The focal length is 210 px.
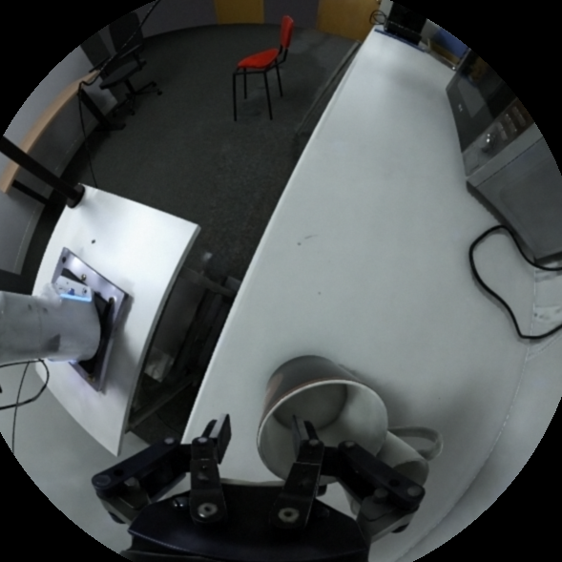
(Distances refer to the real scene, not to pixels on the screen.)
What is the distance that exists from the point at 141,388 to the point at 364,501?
55.76 inches

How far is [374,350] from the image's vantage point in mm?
207

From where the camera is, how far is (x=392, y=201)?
236 millimetres

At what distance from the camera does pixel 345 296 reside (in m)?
0.215

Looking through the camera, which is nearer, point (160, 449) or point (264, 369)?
point (160, 449)

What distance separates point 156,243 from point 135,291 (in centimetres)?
10.7

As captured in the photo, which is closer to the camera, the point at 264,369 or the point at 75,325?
the point at 264,369

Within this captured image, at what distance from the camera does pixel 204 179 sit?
1.208 m

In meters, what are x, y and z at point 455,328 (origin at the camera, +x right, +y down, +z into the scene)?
(0.235, 0.062, 0.214)

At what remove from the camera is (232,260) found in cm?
113.0

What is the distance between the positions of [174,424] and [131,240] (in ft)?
3.821

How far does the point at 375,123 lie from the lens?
26.1 centimetres

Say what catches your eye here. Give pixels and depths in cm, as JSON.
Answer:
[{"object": "red chair", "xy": [248, 62], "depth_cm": 86.9}, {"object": "black power cable", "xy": [492, 294], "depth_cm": 20.6}]

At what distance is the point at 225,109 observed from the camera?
1.330 meters

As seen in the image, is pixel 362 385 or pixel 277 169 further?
pixel 277 169

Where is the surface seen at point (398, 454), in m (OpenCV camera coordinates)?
(0.089, 0.127, 0.103)

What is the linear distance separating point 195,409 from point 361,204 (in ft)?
0.998

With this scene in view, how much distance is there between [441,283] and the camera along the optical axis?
8.73 inches
